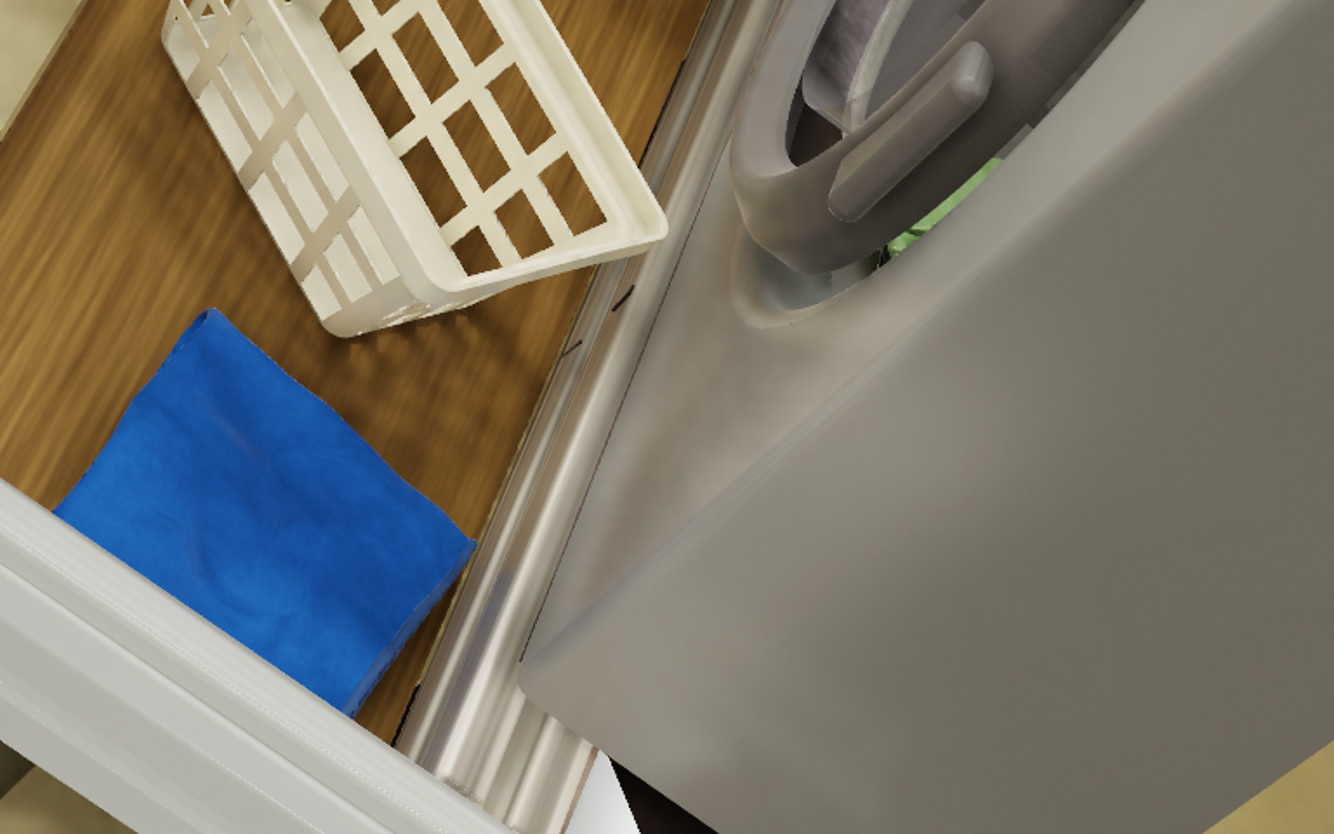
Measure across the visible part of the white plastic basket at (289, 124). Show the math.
Real span ~ 10.2 cm
Edge pixels: (257, 211), (562, 38)
Span in the image = sqrt((562 - 257)**2 + (211 - 38)**2) = 351 px
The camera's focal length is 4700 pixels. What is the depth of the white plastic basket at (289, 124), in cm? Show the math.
Depth = focal length * real span / span in the image = 4700 * 10.2 / 351 = 136.6 cm
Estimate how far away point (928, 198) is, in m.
1.186
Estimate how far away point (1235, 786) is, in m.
1.196
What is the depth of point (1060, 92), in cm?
138.0
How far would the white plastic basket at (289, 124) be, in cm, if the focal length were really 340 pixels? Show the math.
Depth = focal length * real span / span in the image = 340 * 10.2 / 351 = 9.9 cm
